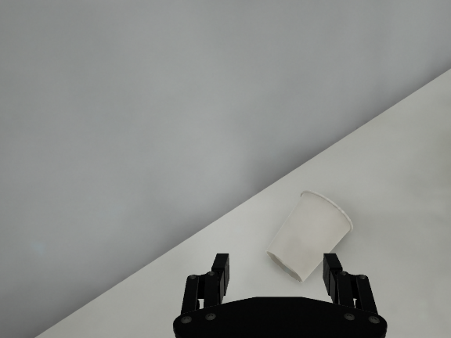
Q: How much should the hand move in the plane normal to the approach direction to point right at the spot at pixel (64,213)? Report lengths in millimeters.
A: left by 231; down by 11
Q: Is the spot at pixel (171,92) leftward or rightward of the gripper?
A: left
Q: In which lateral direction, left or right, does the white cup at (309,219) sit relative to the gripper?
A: right
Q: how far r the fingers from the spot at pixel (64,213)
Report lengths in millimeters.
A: 269
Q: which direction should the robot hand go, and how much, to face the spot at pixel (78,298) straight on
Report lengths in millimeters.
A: left by 254; down by 139
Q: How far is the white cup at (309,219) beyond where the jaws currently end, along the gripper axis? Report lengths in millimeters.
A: 124
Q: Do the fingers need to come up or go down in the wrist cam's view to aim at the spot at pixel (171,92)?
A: up
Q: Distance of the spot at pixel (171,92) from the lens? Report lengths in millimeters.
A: 337
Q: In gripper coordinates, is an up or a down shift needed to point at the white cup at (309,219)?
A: down
